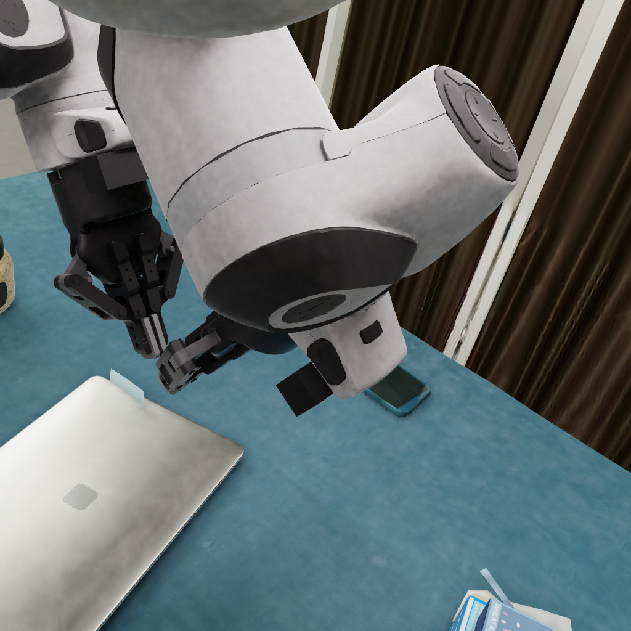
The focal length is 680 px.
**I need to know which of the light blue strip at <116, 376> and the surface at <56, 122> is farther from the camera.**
the light blue strip at <116, 376>

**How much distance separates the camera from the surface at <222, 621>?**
60.6 cm

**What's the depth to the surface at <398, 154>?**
30.7 cm

